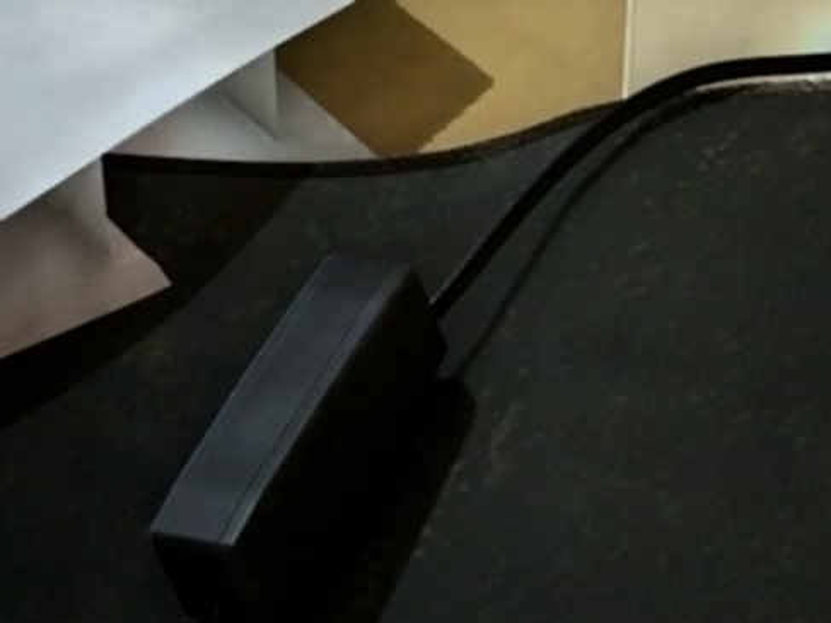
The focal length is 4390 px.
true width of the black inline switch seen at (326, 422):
0.9 inches
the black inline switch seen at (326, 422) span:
2.3 inches
